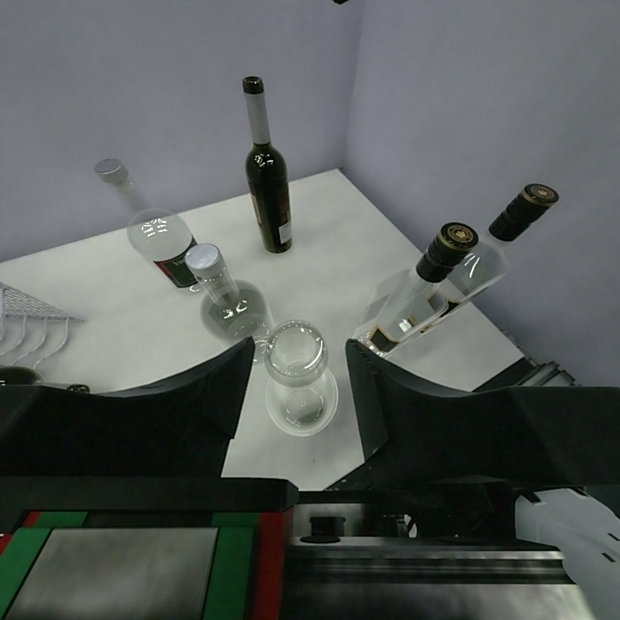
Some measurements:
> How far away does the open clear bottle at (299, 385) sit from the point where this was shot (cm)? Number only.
10.2
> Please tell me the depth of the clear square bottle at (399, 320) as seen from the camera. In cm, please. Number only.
23.3
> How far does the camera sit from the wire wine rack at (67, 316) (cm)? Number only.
41.0
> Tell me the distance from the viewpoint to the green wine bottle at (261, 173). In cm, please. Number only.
35.7
